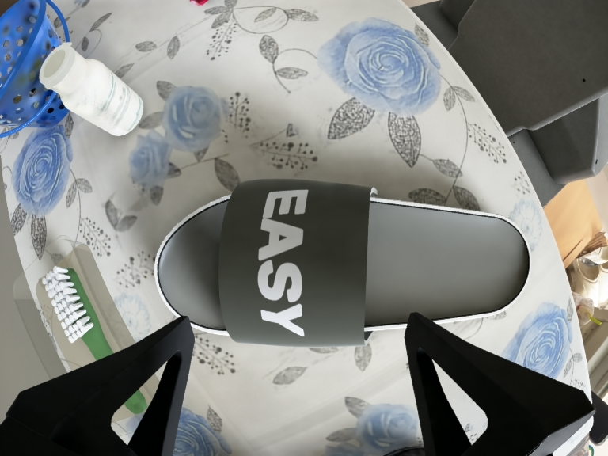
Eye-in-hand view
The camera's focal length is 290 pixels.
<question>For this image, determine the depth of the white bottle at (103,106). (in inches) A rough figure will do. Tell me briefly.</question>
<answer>The range from the camera to the white bottle at (103,106) is 7 inches.</answer>
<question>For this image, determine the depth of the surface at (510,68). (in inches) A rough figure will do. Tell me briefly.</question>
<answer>The range from the camera to the surface at (510,68) is 11 inches.</answer>
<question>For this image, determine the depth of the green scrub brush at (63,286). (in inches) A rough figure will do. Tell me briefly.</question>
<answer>The range from the camera to the green scrub brush at (63,286) is 7 inches.</answer>
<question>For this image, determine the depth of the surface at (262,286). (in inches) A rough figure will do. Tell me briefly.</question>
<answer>The range from the camera to the surface at (262,286) is 6 inches.</answer>
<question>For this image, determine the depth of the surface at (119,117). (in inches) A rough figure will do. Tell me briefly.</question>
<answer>The range from the camera to the surface at (119,117) is 8 inches.</answer>
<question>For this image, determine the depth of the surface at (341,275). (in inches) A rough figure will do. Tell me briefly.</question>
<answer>The range from the camera to the surface at (341,275) is 5 inches.</answer>
